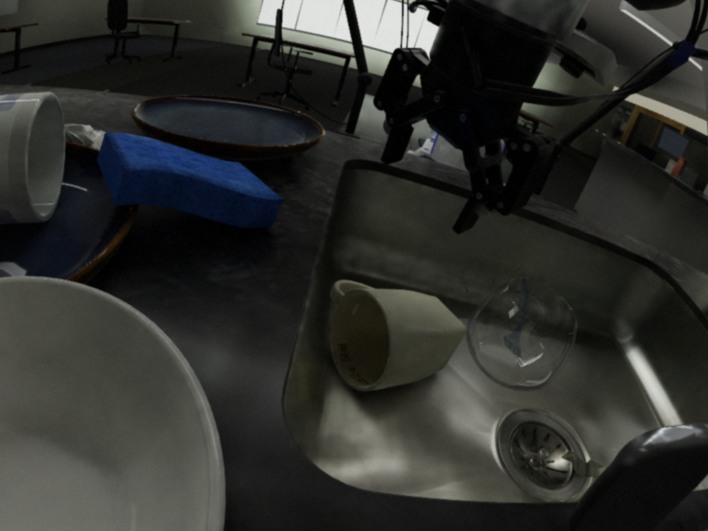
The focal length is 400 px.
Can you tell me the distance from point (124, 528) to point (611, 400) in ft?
1.77

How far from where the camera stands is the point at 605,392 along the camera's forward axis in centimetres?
43.7

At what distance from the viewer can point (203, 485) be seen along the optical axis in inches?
3.22

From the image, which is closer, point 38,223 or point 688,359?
point 38,223

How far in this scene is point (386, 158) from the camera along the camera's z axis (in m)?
0.34

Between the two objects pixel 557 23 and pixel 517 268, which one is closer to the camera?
pixel 557 23

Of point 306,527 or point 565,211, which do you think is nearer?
point 306,527

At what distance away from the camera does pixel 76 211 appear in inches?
8.67

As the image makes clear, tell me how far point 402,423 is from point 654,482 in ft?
1.00

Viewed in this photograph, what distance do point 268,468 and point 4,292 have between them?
4.66 inches

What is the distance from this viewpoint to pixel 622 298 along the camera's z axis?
0.55 meters

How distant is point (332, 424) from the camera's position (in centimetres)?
31.7

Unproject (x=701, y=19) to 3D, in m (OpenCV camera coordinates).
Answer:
(0.249, -0.184, 0.168)

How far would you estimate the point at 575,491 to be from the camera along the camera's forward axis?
306 millimetres

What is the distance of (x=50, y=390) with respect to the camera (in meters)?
0.11

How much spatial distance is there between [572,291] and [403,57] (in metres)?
0.45

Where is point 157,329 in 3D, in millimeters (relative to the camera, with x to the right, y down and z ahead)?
(-59, 19, 108)
